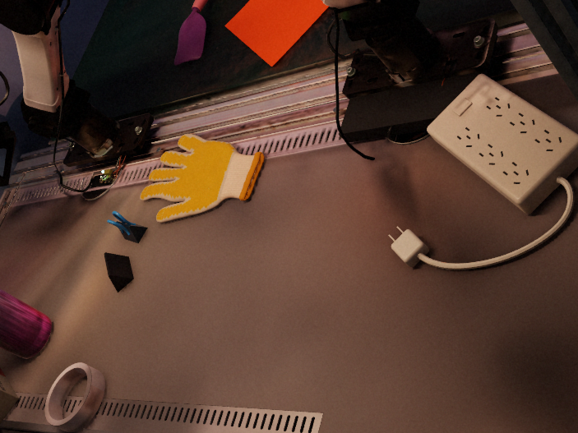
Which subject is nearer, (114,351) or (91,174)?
(114,351)

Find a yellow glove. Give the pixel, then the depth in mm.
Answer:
(227, 168), 1178 mm

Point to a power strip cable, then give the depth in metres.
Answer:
(410, 255), 0.879 metres

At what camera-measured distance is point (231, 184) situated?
115.5 cm

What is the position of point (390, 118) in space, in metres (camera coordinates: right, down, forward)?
(0.119, -0.114, 0.999)

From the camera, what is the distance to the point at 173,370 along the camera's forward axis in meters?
1.04

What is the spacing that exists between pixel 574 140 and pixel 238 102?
1.933 feet

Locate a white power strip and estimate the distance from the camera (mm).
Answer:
[504, 155], 855 mm

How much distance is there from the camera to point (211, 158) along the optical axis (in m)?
1.22

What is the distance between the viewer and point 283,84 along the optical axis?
127.1cm

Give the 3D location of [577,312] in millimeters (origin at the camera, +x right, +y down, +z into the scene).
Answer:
(253, 84, 746)

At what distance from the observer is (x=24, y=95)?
1308 millimetres

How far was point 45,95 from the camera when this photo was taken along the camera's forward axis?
1297 millimetres

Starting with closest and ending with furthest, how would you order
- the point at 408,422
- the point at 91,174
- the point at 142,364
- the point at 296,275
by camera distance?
1. the point at 408,422
2. the point at 296,275
3. the point at 142,364
4. the point at 91,174

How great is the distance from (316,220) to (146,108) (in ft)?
1.74

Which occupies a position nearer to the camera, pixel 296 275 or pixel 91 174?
pixel 296 275

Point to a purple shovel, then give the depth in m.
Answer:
(195, 38), 1.428 m

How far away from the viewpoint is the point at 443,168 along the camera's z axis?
93.9 cm

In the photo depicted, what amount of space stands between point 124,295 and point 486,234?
553mm

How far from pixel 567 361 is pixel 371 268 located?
0.850 feet

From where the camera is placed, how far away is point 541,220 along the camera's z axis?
821 millimetres
